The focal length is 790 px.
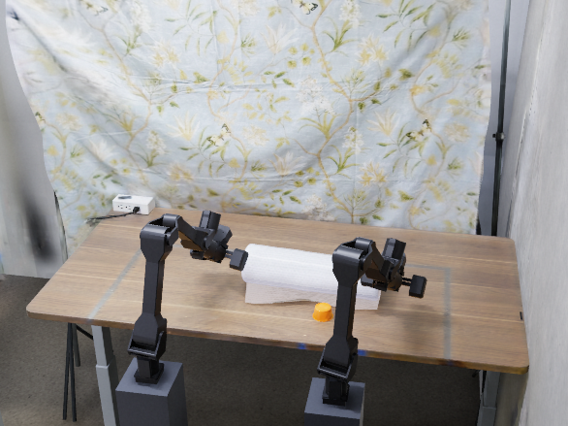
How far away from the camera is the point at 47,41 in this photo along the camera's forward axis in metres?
2.673

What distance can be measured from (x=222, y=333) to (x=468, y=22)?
1.254 meters

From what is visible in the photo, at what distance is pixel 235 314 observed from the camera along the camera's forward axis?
2.347 meters

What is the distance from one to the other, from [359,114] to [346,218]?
0.399 m

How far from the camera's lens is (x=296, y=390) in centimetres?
336.3

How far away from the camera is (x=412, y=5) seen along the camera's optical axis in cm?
250.2

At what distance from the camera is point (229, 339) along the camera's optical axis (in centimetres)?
226.9

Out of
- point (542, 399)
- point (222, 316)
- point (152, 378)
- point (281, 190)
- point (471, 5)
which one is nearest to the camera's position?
point (542, 399)

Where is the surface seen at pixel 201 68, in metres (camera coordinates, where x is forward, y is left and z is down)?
(2.655, 0.278, -0.485)

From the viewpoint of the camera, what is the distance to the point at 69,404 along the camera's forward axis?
129.89 inches

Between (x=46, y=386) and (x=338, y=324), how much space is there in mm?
1933

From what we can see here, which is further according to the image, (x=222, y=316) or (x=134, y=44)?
(x=134, y=44)

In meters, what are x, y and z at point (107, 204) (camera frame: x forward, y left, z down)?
(2.988, 0.669, -0.033)

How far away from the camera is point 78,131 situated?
2845 millimetres

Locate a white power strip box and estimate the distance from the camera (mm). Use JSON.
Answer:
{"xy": [135, 206], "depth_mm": 2914}

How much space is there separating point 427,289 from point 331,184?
555 mm

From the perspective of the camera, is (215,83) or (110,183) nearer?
(215,83)

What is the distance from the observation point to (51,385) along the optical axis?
11.174ft
